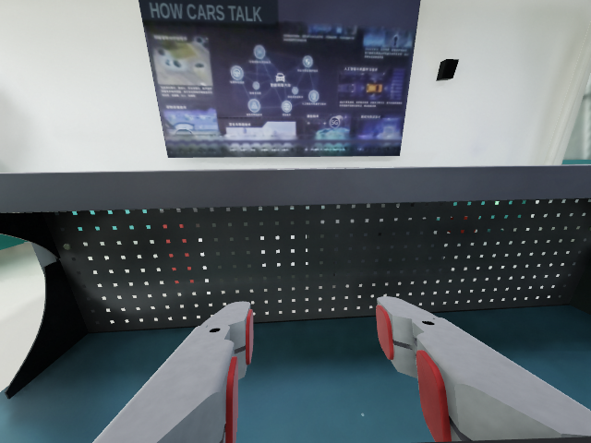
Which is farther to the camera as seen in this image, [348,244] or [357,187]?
[348,244]

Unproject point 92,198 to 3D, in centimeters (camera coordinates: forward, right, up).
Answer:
(20.5, -21.9, 2.4)

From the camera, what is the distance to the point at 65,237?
0.437m

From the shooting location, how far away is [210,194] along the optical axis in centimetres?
21.2

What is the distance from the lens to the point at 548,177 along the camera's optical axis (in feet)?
0.767

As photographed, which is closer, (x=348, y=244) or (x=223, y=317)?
(x=223, y=317)

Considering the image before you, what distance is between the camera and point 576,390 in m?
0.369

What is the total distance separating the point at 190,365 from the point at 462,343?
0.387 feet

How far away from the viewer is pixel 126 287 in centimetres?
48.2

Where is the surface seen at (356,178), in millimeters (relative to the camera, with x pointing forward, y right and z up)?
(218, 71, 49)

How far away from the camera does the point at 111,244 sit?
448 millimetres

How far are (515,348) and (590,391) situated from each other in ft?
0.332

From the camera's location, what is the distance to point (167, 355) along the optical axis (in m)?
0.447

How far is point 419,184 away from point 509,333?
0.597m

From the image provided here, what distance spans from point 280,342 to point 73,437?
0.370 metres

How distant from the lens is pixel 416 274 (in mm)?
528

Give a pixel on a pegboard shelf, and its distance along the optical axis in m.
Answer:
[75, 305], 0.481 m

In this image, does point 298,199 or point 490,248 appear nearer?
point 298,199
